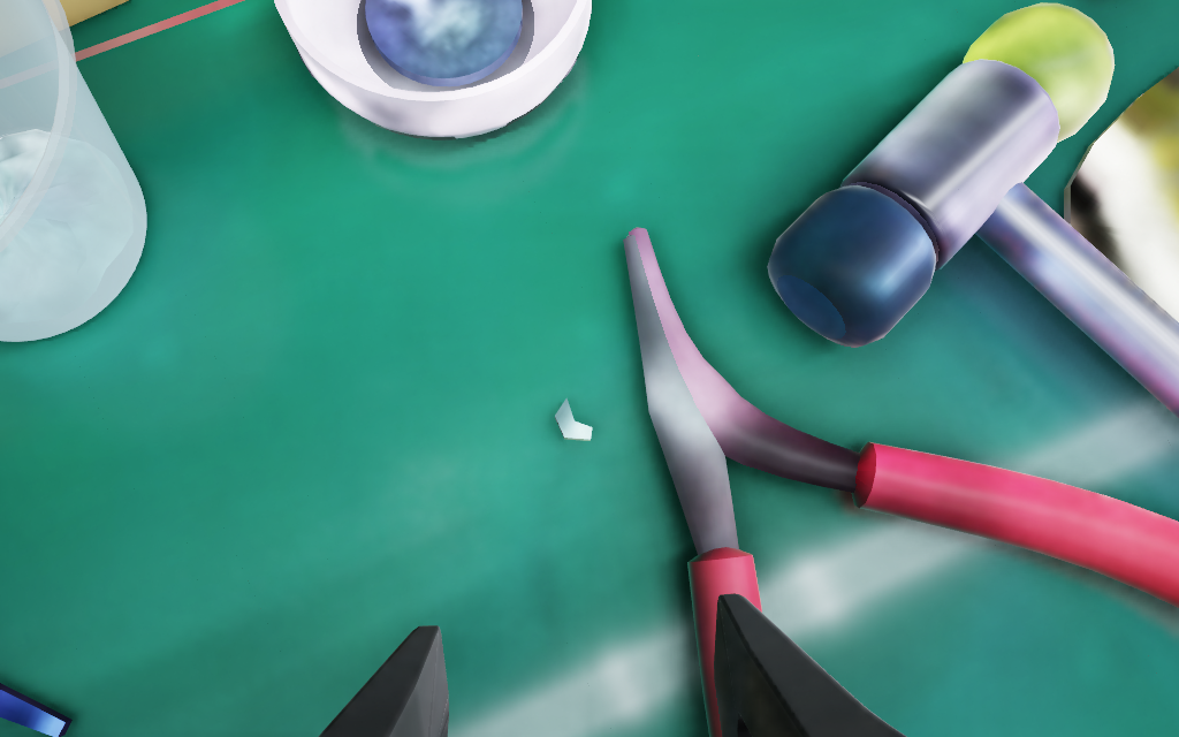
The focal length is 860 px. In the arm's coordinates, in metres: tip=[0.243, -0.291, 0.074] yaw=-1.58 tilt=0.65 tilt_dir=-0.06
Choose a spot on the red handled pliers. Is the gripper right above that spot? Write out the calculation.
Red handled pliers: at (693, 447)
Going straight down, the gripper lands at: (568, 608)
Gap right in the image ≈ 0.027 m
Gap up in the image ≈ 0.030 m
Image right, in the arm's axes = (cos(yaw), sin(yaw)) = (cos(-1.58), sin(-1.58)) = (-0.009, -1.000)
Image up, in the arm's axes = (-sin(yaw), cos(yaw)) = (1.000, -0.009)
Move = gap right × image right + gap up × image up = 0.027 × (-0.009, -1.000) + 0.030 × (1.000, -0.009) = (0.030, -0.027) m
New position = tip + move = (0.243, -0.291) + (0.030, -0.027) = (0.273, -0.318) m
Distance to move = √(0.030² + (-0.027)²) = 0.040 m
Lined up (within 0.02 m)? 0.040 ≥ 0.02, so no
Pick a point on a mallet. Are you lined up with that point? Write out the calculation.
Mallet: at (858, 247)
Going straight down, the gripper lands at: (568, 608)
Gap right in the image ≈ 0.056 m
Gap up in the image ≈ 0.065 m
Image right, in the arm's axes = (cos(yaw), sin(yaw)) = (cos(-1.58), sin(-1.58)) = (-0.009, -1.000)
Image up, in the arm's axes = (-sin(yaw), cos(yaw)) = (1.000, -0.009)
Move = gap right × image right + gap up × image up = 0.056 × (-0.009, -1.000) + 0.065 × (1.000, -0.009) = (0.064, -0.057) m
New position = tip + move = (0.243, -0.291) + (0.064, -0.057) = (0.307, -0.348) m
Distance to move = √(0.064² + (-0.057)²) = 0.086 m
Lined up (within 0.02 m)? 0.086 ≥ 0.02, so no
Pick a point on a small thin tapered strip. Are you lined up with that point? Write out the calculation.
Small thin tapered strip: at (36, 714)
Going straight down, the gripper lands at: (568, 608)
Gap right in the image ≈ -0.100 m
Gap up in the image ≈ -0.014 m
Image right, in the arm's axes = (cos(yaw), sin(yaw)) = (cos(-1.58), sin(-1.58)) = (-0.009, -1.000)
Image up, in the arm's axes = (-sin(yaw), cos(yaw)) = (1.000, -0.009)
Move = gap right × image right + gap up × image up = -0.100 × (-0.009, -1.000) + (-0.014) × (1.000, -0.009) = (-0.013, 0.100) m
New position = tip + move = (0.243, -0.291) + (-0.013, 0.100) = (0.230, -0.191) m
Distance to move = √((-0.013)² + 0.100²) = 0.101 m
Lined up (within 0.02 m)? 0.101 ≥ 0.02, so no
